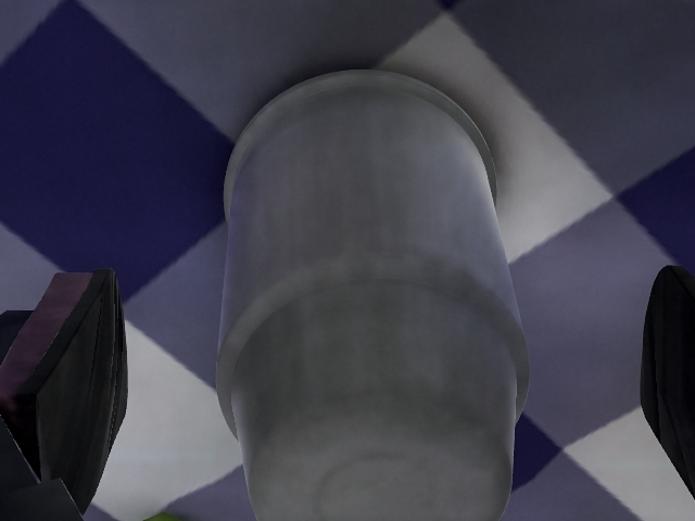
Of the two, pixel (109, 272) and the grey shaker located at (390, 411), which one is farther back?
pixel (109, 272)
Compute the depth of pixel (116, 36) in camera coordinates.
14.6 cm
Can you measure pixel (580, 217) to the grey shaker located at (390, 411)?
8.1 cm
Is it pixel (580, 217) or pixel (14, 317) that's closer to the camera?
pixel (14, 317)
Say the depth of pixel (162, 429).
18.8 cm
How far away from the viewer does pixel (144, 210) sit?
16.2 cm
i need the depth for pixel (593, 282)
17.2 cm
Determine the distance from pixel (144, 210) to pixel (162, 429).
5.0 cm
